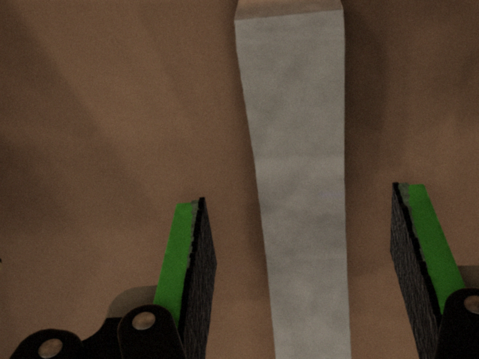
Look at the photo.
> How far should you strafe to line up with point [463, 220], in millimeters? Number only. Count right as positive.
+56
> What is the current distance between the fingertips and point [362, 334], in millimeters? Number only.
82
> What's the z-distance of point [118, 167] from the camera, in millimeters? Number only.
186
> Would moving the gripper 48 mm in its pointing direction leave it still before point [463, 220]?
No
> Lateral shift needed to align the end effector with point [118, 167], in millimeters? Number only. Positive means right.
-58
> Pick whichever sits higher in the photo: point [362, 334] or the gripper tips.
The gripper tips
